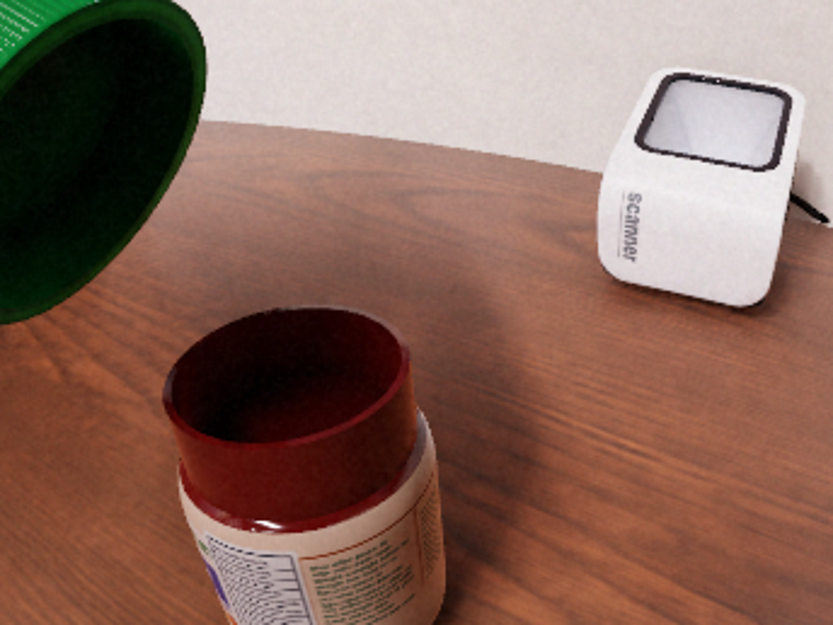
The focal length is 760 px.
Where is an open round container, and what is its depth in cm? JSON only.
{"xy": [342, 483], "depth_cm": 16.0}
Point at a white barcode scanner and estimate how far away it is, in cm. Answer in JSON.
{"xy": [686, 173], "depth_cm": 32.7}
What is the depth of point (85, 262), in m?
0.143
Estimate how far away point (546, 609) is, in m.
0.218
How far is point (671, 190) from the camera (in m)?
0.327
